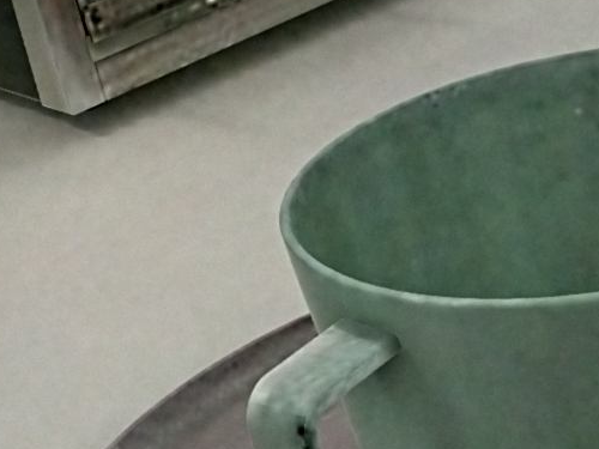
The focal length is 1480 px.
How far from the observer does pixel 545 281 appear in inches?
15.26

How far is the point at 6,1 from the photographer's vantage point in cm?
69.1

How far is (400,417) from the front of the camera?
0.292m

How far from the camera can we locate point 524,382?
26.8 cm

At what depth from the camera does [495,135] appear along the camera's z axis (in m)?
0.373

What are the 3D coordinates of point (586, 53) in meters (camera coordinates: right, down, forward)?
(0.069, -0.041, 0.366)

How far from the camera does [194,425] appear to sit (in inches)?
16.19

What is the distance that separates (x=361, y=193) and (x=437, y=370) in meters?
0.088

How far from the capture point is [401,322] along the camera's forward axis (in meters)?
0.275

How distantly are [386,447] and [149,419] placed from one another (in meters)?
0.114

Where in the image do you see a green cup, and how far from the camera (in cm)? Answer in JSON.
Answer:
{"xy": [491, 266], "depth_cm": 38.3}

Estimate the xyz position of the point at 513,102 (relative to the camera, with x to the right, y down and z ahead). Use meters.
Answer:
(0.052, -0.030, 0.371)

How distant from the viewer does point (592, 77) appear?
0.368m
